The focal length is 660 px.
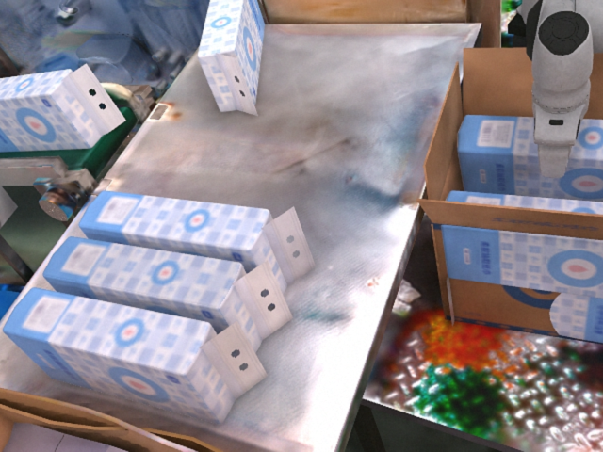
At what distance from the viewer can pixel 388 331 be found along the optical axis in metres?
1.414

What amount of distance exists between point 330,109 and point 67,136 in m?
0.592

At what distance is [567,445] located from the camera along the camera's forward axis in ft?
3.854

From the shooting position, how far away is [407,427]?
5.798 feet

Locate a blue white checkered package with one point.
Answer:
(49,112)

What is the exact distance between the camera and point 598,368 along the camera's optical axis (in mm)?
1253

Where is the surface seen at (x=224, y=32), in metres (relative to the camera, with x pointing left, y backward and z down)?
(0.170, -1.473, -0.430)

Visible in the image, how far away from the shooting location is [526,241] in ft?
3.693

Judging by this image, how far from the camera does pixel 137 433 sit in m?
0.943

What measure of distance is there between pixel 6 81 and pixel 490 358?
1231mm

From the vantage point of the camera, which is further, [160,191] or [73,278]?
[160,191]

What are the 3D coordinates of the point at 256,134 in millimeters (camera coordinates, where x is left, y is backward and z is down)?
(99, -1463, -202)

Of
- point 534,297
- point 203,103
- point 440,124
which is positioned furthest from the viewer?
point 203,103

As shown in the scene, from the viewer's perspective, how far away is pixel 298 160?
137.2 centimetres

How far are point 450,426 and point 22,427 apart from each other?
76.1cm

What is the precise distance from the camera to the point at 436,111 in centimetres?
136.9

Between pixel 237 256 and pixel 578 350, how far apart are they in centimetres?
70.2

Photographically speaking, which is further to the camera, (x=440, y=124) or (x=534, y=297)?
(x=534, y=297)
